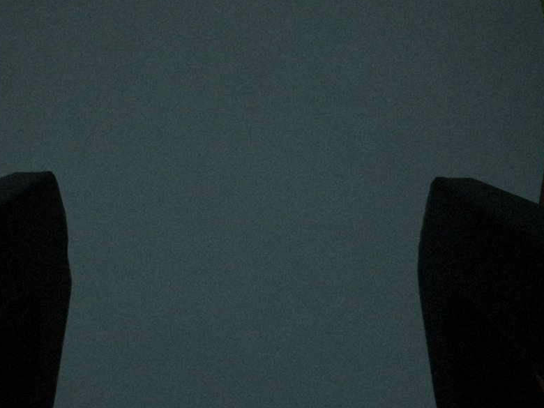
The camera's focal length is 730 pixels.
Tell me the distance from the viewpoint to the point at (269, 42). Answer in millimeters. Estimated at 354mm.
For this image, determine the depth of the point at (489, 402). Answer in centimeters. It's 7.3cm away.
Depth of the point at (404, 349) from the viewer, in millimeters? 484mm, roughly.
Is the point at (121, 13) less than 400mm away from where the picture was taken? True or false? True.
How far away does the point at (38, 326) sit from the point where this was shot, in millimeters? I'd say 76mm.
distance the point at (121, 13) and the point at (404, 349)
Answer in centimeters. Estimated: 28.5cm.
